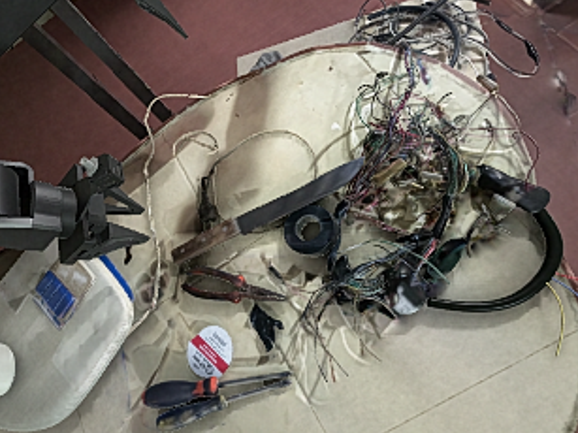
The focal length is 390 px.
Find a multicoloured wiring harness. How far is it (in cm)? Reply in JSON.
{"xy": [516, 192], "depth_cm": 46.0}
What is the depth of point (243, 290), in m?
0.568
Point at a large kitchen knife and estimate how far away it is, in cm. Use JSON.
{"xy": [349, 174], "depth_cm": 52.9}
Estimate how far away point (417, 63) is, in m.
0.569
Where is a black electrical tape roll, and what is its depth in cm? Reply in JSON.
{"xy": [290, 234], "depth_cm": 54.5}
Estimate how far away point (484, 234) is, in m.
0.480
